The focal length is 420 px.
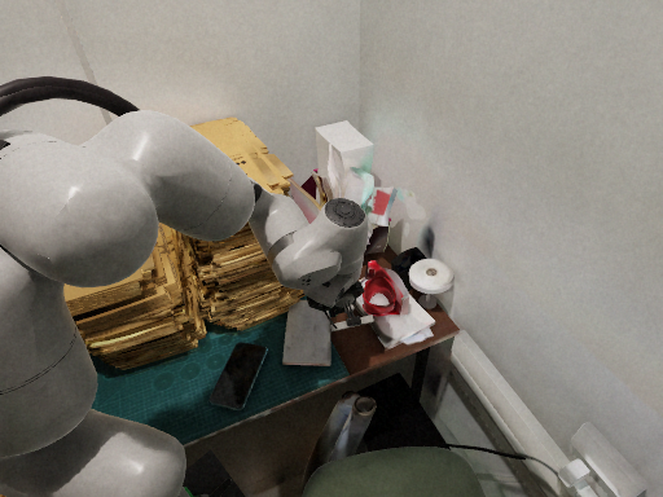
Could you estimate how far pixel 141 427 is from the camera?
496 millimetres

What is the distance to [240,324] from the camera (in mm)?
1045

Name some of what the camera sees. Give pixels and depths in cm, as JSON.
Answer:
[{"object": "red tape dispenser", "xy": [376, 275], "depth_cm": 112.1}]

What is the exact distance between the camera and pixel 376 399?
1314mm

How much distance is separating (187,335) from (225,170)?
65.2 centimetres

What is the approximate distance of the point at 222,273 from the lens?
91.7cm

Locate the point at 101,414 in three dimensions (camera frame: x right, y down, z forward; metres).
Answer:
(-0.283, 0.205, 0.514)

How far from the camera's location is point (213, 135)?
3.339 ft

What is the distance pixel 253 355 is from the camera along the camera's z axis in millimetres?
996

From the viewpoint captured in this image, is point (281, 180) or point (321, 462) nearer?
point (281, 180)

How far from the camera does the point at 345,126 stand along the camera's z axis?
1.20 meters

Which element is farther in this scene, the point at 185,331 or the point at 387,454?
the point at 387,454

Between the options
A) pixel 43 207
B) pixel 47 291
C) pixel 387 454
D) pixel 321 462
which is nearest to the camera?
pixel 43 207

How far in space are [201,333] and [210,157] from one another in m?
0.68

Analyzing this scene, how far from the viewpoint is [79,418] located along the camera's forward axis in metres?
0.43

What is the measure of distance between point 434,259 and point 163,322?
2.192 ft

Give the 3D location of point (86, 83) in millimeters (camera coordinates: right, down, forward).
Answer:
(-248, -167, 422)

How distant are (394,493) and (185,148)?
3.118 ft
